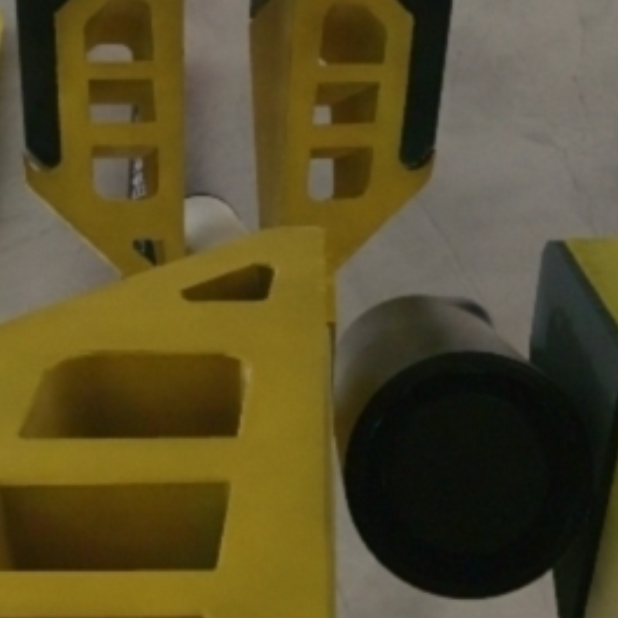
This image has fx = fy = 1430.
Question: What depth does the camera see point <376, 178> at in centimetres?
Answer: approximately 23.8 centimetres

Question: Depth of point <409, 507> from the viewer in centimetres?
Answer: approximately 8.4 centimetres

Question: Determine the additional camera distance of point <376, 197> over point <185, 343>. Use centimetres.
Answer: approximately 16.3 centimetres

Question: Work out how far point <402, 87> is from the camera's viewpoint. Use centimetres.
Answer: approximately 23.2 centimetres

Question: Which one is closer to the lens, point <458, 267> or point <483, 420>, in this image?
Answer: point <483, 420>

